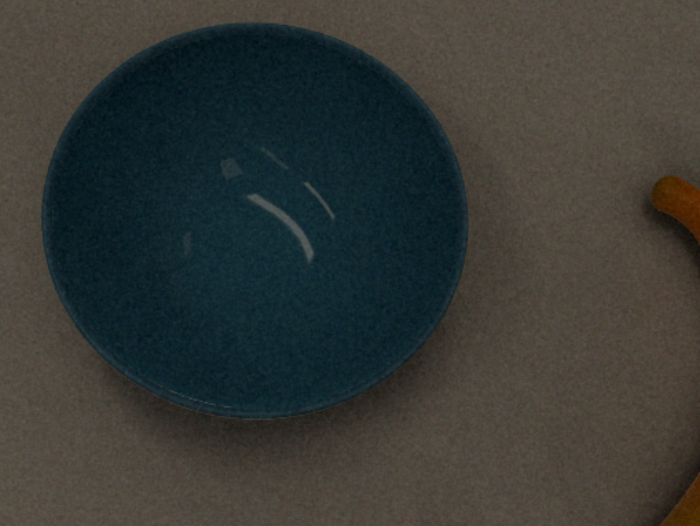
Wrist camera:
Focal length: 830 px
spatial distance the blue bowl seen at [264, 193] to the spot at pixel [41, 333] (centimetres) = 10.7
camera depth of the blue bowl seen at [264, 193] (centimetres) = 35.2
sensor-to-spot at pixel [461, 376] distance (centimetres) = 34.5
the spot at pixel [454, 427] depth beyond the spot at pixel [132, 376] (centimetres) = 7.4
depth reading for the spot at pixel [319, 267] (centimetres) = 34.5
